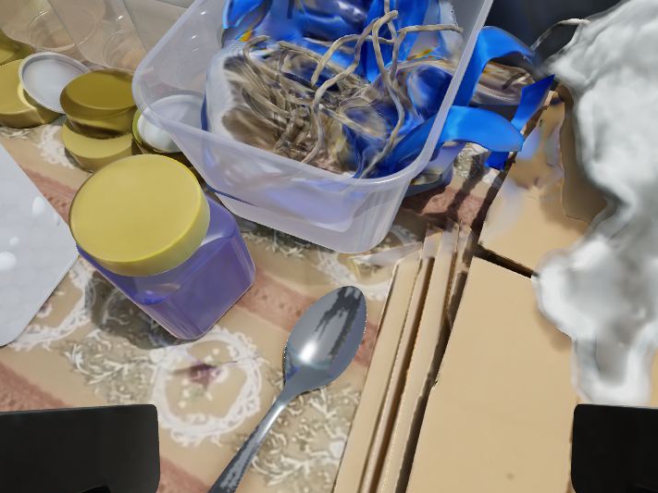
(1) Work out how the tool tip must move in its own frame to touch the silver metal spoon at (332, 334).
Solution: Measured from the fingertips in the end effector's frame, the silver metal spoon at (332, 334) lies 1 cm left, 3 cm down and 18 cm forward.
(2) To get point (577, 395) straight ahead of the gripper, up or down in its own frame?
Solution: In the tool frame, the vertical direction toward point (577, 395) is down.
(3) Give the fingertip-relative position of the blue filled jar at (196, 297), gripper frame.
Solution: Measured from the fingertips in the gripper frame, the blue filled jar at (196, 297) lies 8 cm left, 0 cm up and 15 cm forward.
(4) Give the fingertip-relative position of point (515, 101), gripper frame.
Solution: Measured from the fingertips in the gripper frame, point (515, 101) lies 12 cm right, 13 cm up and 26 cm forward.
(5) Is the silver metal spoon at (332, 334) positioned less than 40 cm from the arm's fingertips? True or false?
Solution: true
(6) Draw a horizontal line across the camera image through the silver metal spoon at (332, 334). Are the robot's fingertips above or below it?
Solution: In the camera image, the robot's fingertips are below the silver metal spoon at (332, 334).
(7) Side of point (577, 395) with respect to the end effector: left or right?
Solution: To reach point (577, 395), the hand has to go right.
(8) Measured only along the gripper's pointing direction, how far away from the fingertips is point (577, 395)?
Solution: Along where the gripper points, the separation between its tips and point (577, 395) is 15 cm.
